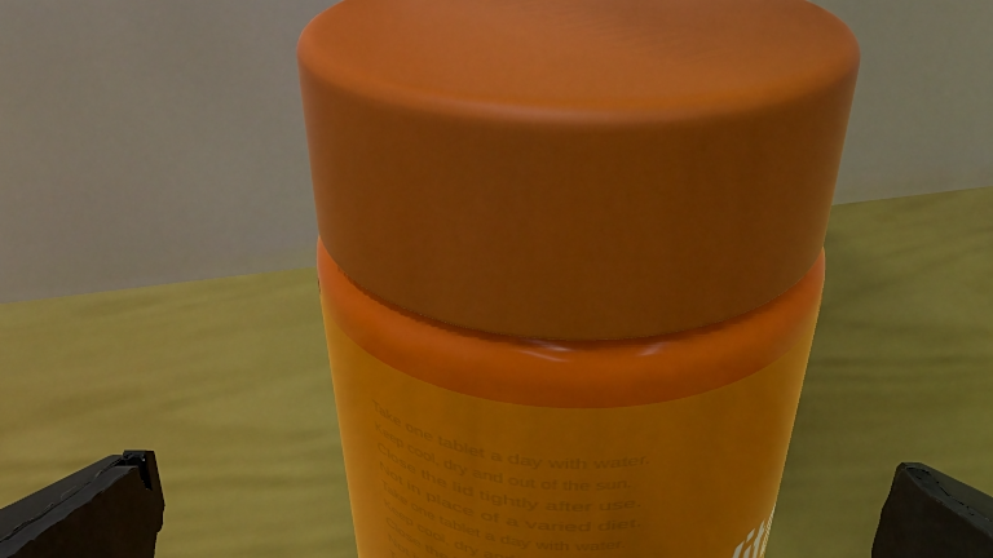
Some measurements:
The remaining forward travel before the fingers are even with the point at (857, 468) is 5.4 cm.
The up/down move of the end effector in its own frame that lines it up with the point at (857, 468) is 4.2 cm down.
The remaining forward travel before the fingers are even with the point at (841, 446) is 6.0 cm.
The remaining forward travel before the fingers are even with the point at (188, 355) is 9.1 cm.
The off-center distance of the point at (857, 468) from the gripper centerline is 6.9 cm to the right.
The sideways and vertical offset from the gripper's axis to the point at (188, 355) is 7.9 cm to the left and 4.2 cm down.
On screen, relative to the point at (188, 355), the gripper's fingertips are lower.
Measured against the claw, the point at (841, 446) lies right.
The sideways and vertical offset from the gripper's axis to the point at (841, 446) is 6.8 cm to the right and 4.2 cm down.
